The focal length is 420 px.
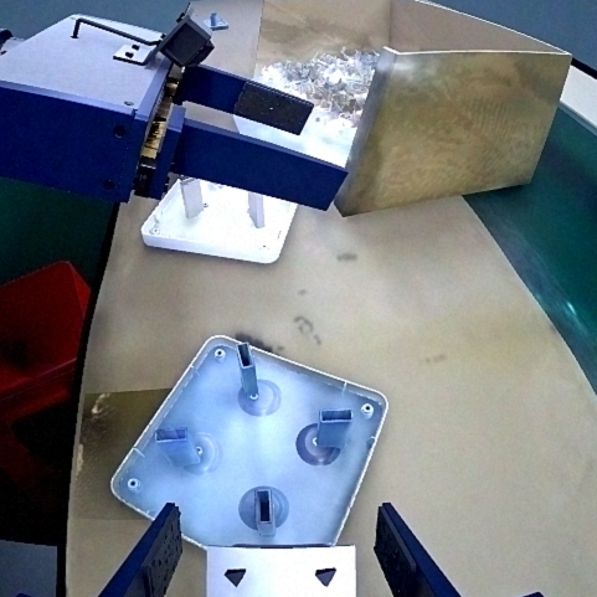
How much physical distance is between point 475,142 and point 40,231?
5.934 feet

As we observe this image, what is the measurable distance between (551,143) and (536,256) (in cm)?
36.3

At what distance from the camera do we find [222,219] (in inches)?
16.79

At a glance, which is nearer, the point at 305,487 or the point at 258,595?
the point at 258,595

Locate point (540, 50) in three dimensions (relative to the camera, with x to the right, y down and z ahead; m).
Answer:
(0.301, -0.293, 0.385)

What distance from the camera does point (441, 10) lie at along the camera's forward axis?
1.727ft

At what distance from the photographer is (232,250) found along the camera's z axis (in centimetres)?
38.2

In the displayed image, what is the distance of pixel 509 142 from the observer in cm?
42.1

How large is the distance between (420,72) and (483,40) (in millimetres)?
285

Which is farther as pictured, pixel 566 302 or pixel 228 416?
pixel 566 302

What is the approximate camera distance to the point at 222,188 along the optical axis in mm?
461

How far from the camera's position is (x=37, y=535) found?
80.0 cm

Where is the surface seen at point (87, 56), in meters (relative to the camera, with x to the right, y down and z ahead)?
(-0.105, -0.120, 0.165)

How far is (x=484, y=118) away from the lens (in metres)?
0.378

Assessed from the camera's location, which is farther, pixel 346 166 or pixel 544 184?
pixel 544 184

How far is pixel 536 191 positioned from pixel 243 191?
1.298 feet

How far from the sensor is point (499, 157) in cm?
43.6
